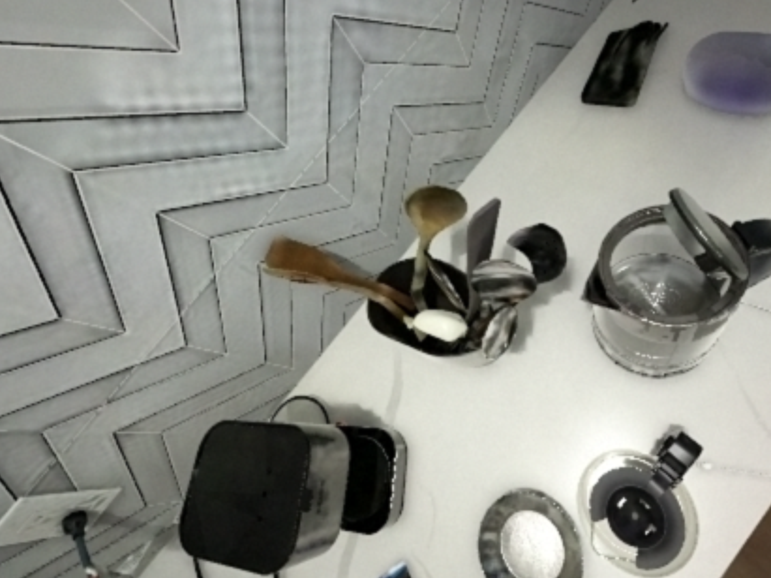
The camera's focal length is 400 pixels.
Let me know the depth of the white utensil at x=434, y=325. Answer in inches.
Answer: 19.3in
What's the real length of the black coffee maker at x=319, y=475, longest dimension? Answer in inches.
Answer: 11.2in
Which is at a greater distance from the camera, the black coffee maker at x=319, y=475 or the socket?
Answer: the socket
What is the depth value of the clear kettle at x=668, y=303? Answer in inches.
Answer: 20.0in
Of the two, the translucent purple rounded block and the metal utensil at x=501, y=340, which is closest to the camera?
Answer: the metal utensil
